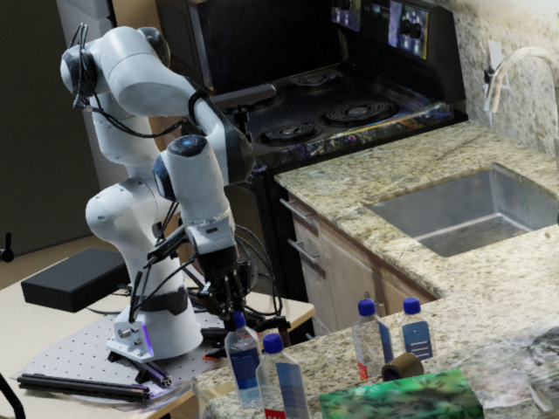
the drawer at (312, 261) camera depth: 3.93 metres
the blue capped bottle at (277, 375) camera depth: 2.29 metres
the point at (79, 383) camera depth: 3.10 metres
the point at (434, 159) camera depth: 3.95 metres
